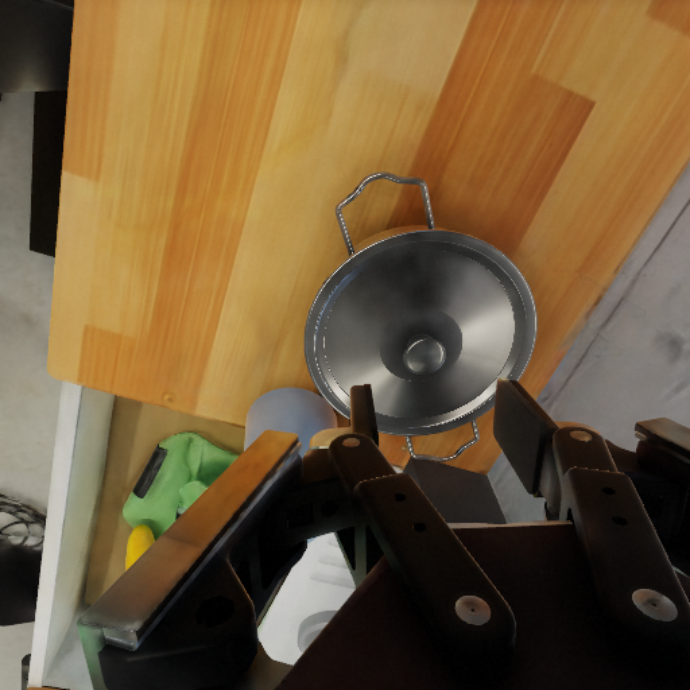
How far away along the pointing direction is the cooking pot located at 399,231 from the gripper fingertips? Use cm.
About 5.4 centimetres.
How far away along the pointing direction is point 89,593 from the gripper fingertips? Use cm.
About 20.7 centimetres.
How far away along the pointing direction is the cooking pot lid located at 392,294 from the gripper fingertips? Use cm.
About 3.7 centimetres.
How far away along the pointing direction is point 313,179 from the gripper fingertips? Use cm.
About 6.2 centimetres.
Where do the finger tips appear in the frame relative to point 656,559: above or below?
Above.
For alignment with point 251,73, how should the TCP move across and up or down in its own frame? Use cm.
Left by 6.5 centimetres; up by 11.3 centimetres.
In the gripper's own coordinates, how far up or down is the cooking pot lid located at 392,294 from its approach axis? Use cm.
Up by 3.1 centimetres.
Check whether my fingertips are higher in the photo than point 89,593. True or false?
True.
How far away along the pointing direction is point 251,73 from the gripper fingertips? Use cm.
About 5.5 centimetres.
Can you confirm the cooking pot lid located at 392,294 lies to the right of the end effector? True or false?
False.
